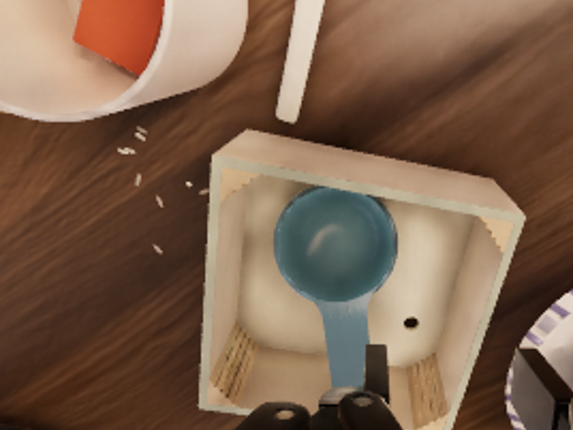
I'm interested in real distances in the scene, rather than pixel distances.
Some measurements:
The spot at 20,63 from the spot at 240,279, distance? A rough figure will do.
14 centimeters
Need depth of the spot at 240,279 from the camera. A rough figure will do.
29 centimeters
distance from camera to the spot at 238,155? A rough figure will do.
21 centimeters
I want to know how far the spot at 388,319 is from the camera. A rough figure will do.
28 centimeters
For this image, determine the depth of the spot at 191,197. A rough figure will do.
28 centimeters
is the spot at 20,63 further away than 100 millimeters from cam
yes
